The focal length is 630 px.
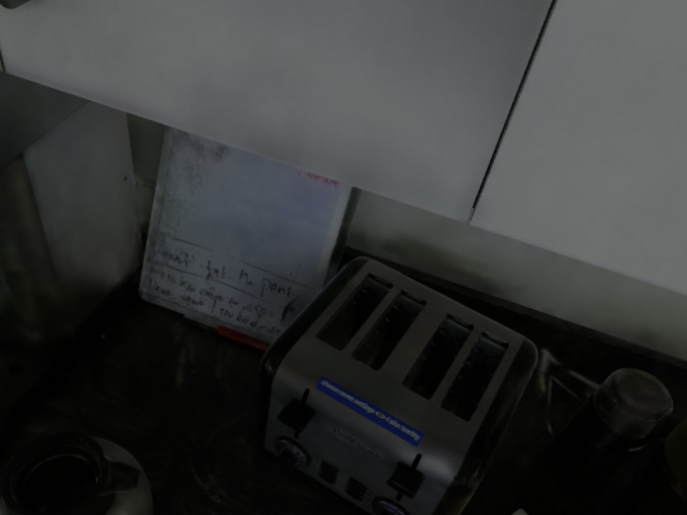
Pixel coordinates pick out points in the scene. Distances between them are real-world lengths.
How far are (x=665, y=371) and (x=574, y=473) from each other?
0.704 ft

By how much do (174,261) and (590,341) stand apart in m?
0.62

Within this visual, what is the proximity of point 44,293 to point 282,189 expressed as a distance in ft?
1.08

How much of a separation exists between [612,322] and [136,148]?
29.67 inches

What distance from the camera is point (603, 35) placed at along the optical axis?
0.38 m

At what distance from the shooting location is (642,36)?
0.37 meters

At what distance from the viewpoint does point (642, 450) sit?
0.91m

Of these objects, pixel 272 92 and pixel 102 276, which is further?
pixel 102 276

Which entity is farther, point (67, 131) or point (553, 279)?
point (553, 279)

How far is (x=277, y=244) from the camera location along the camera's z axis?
89.5 cm

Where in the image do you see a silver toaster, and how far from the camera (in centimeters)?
(360, 426), 67.0 centimeters

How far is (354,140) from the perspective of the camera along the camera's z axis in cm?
47.3

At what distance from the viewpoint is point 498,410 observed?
0.69 metres

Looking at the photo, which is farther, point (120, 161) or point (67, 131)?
point (120, 161)

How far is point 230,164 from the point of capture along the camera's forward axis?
87.7 cm

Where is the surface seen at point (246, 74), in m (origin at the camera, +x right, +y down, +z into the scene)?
(-0.070, -0.129, 0.467)

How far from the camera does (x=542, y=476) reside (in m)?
0.85

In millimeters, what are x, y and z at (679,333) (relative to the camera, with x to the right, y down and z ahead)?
(473, 110, 885)
